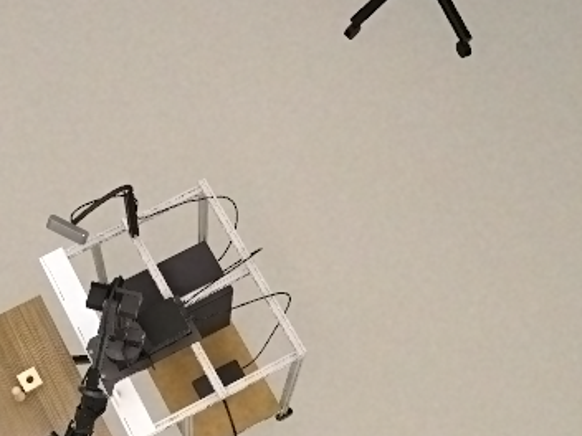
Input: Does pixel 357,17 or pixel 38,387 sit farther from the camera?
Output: Pixel 357,17
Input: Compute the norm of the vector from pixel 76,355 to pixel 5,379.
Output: ~0.68 m
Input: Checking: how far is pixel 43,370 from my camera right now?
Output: ~2.50 m
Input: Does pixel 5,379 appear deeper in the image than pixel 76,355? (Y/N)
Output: N
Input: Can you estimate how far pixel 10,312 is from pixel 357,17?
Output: ~1.66 m
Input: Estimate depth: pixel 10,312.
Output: ~2.55 m
